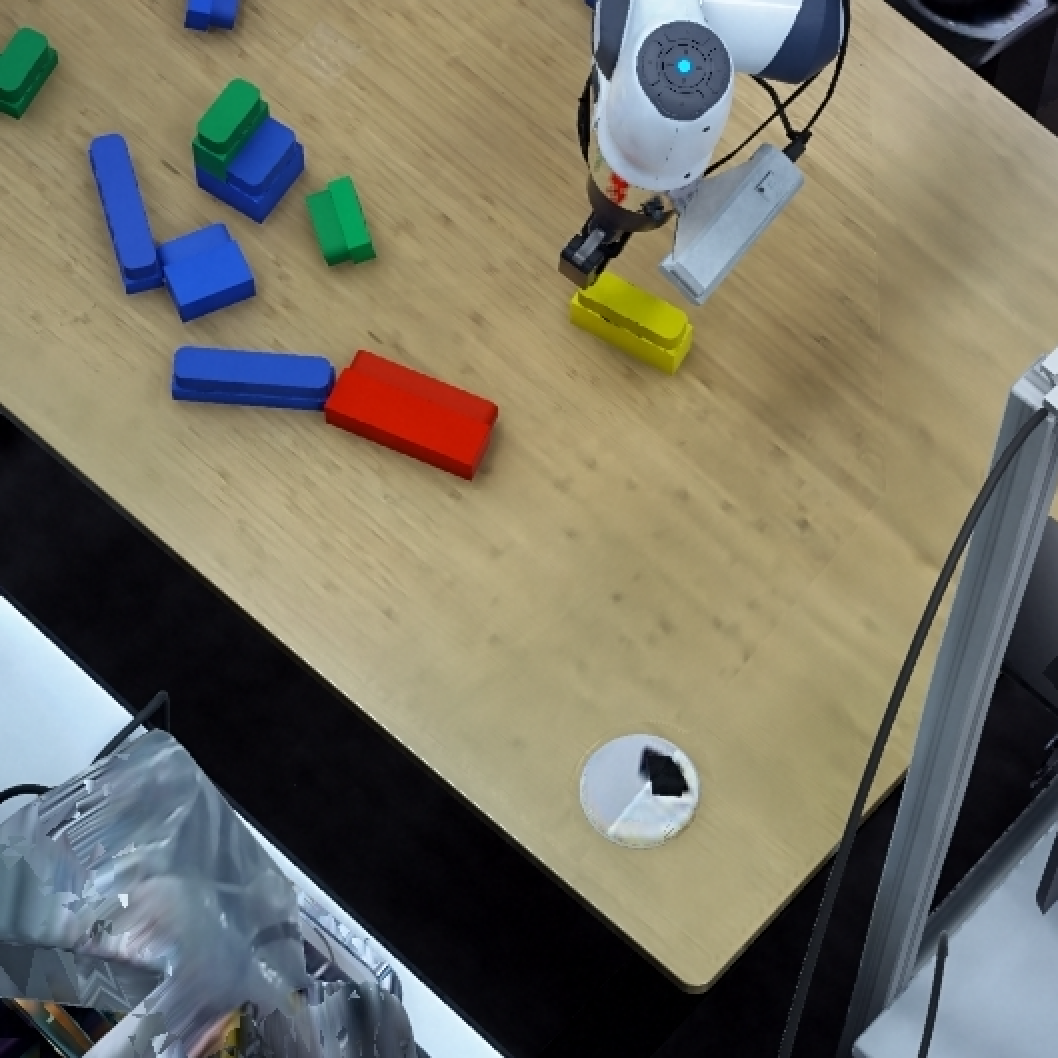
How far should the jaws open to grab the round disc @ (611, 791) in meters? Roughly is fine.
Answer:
0.1 meters
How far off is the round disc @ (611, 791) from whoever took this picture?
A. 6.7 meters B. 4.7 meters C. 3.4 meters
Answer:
C
